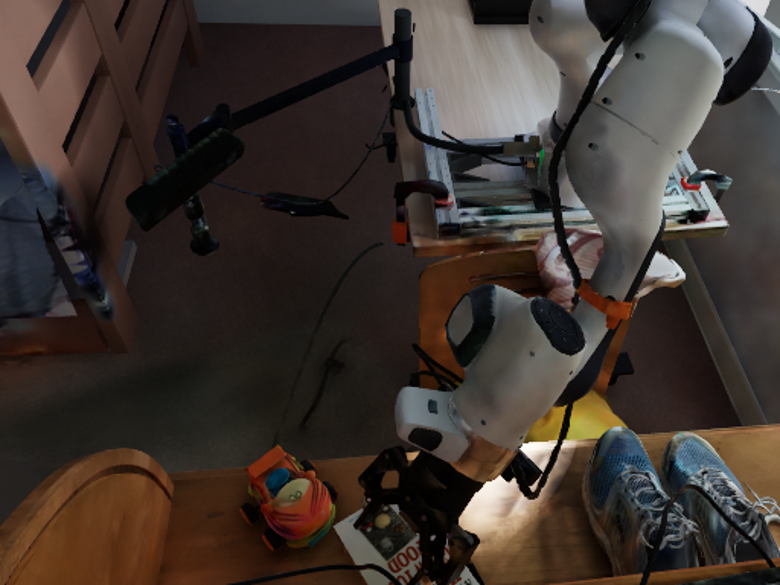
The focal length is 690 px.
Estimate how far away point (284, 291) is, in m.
2.05
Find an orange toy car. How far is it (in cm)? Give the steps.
Location: (287, 480)
Edges: (254, 462), (320, 539)
Size in the image = sqrt((320 - 254)^2 + (539 - 462)^2) = 101 px
Physical size: about 12.5 cm
Depth = focal length * physical size / size in the image = 690 * 12.5 / 101 = 85.4 cm
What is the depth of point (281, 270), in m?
2.11
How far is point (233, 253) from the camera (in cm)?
213.3
